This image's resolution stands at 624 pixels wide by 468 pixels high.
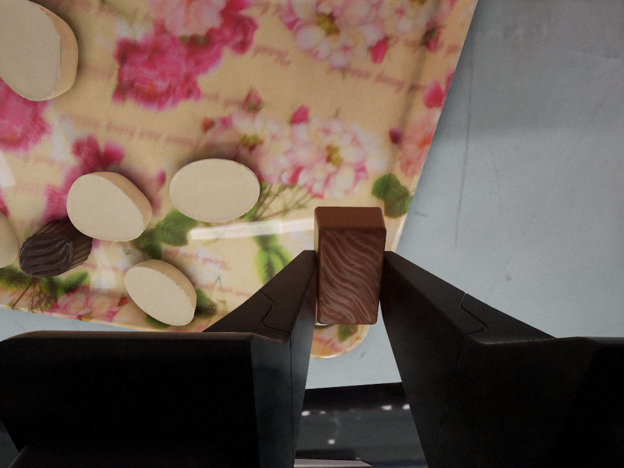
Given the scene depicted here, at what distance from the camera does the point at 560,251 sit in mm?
177

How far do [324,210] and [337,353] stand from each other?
110 millimetres

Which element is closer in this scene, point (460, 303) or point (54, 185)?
point (460, 303)

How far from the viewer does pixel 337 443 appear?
0.238 metres

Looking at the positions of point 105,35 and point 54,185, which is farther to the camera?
point 54,185

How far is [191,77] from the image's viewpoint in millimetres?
142

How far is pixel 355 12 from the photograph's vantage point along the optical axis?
131mm

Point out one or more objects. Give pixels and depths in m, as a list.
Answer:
- brown rectangular chocolate (340, 278): 0.099 m
- dark brown chocolate (66, 253): 0.162 m
- white chocolate (150, 283): 0.170 m

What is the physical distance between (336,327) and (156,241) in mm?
108

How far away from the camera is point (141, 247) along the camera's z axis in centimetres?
17.6

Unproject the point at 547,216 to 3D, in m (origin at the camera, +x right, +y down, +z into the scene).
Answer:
(0.118, -0.009, 0.169)

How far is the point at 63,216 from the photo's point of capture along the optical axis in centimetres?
17.0

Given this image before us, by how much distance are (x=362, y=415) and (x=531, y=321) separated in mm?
121

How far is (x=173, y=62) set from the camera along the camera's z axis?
5.50 inches

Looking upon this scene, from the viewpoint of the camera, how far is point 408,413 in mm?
225

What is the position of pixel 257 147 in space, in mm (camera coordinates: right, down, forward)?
(-25, -39, 153)

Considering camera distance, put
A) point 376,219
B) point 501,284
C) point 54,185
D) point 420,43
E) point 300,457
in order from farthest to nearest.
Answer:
point 300,457 > point 501,284 > point 54,185 > point 420,43 > point 376,219

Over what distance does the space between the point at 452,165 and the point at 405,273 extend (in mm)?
95
